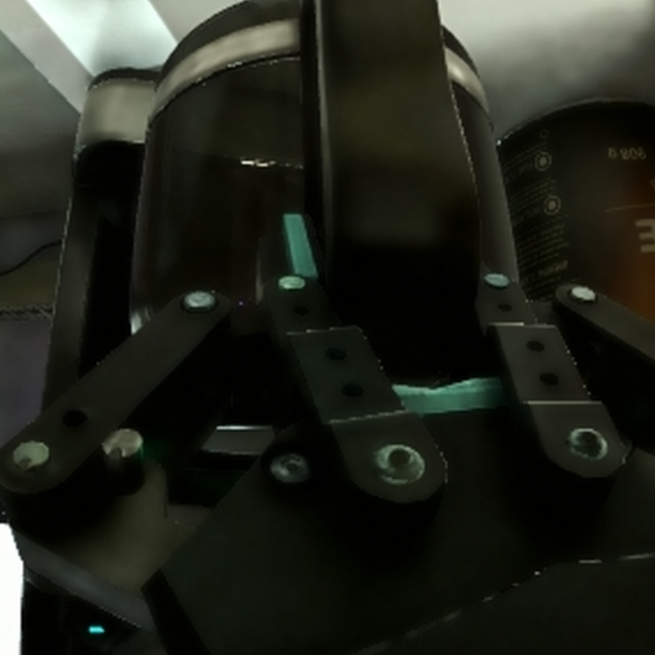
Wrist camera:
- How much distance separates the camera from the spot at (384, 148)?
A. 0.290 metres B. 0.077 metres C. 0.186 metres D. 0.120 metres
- D
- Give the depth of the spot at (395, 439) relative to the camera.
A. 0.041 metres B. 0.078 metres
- B
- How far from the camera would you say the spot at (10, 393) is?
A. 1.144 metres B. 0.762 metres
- B
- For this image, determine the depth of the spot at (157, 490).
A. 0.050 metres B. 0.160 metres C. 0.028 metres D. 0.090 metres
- D
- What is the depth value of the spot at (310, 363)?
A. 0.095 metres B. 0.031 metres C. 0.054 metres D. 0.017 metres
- A
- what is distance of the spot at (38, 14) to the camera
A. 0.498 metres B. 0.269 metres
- B
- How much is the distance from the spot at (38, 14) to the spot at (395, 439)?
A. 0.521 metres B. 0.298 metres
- B
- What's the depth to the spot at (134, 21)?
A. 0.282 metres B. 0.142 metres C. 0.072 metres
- A
